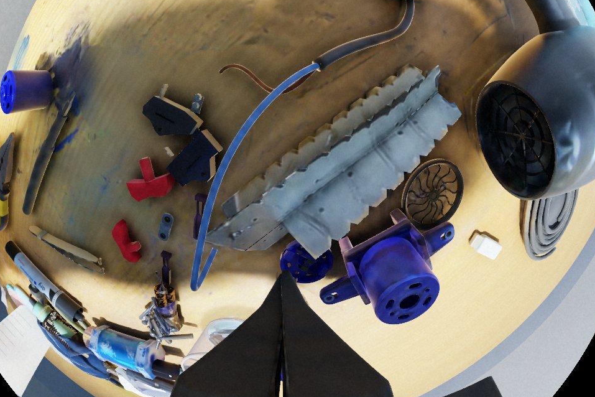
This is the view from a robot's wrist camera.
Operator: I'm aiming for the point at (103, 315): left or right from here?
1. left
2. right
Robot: 1. left
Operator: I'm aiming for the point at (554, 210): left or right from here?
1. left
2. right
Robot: 2. right
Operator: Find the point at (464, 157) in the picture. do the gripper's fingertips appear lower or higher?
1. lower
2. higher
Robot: 1. lower
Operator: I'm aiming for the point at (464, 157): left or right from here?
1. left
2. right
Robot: 2. right
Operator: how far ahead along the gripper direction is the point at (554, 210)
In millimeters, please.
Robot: 9 mm
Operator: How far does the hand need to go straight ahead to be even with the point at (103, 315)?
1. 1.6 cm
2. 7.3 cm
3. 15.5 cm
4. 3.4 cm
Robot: 1. 1.6 cm
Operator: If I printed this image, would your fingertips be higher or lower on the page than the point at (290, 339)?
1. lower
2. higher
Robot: 2. higher
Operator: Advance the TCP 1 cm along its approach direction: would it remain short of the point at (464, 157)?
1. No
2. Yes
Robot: 2. Yes
